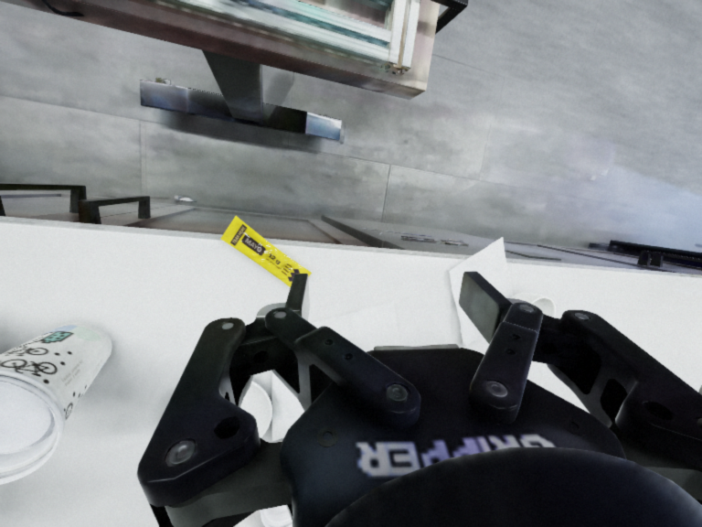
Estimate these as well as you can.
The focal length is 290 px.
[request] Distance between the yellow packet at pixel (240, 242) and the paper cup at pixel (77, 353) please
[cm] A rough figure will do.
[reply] Just about 18 cm.
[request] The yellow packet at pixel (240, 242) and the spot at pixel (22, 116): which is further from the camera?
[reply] Looks like the spot at pixel (22, 116).
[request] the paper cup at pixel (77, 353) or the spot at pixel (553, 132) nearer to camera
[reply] The paper cup at pixel (77, 353) is the nearer one.
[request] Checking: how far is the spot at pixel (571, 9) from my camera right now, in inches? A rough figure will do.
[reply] Depth: 51 in.
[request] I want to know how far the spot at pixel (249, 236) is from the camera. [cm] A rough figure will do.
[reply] Somewhere near 34 cm.
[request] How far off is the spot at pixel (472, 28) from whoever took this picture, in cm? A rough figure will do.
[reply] I'd estimate 120 cm.
